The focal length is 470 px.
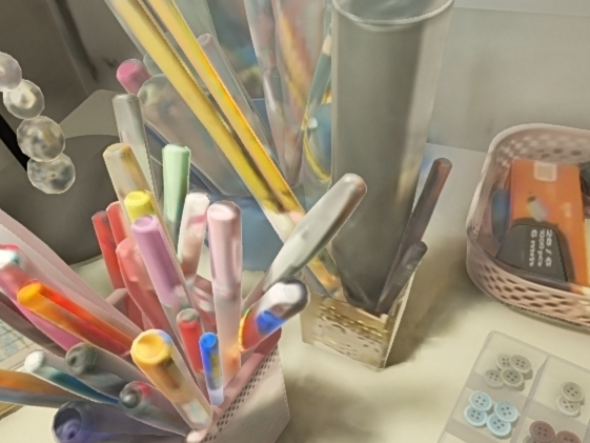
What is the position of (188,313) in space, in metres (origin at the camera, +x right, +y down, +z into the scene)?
(-0.034, 0.030, 0.143)

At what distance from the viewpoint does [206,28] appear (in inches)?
9.72

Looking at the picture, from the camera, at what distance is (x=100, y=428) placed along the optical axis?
129 mm

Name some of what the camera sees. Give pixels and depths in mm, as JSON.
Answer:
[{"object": "grey upright tube", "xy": [406, 39], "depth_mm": 153}]

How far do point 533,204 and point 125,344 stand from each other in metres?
0.278

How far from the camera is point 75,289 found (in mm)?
189

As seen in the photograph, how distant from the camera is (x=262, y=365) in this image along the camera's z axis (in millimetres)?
191

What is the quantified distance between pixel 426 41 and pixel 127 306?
16.4cm

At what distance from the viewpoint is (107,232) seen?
0.644 feet

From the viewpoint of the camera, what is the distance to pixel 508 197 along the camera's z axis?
339 millimetres

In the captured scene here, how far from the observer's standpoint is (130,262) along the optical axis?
15.9cm

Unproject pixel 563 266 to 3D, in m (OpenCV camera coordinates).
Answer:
(0.158, 0.031, 0.286)

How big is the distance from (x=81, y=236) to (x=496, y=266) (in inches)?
11.55

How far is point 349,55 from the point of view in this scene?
163mm
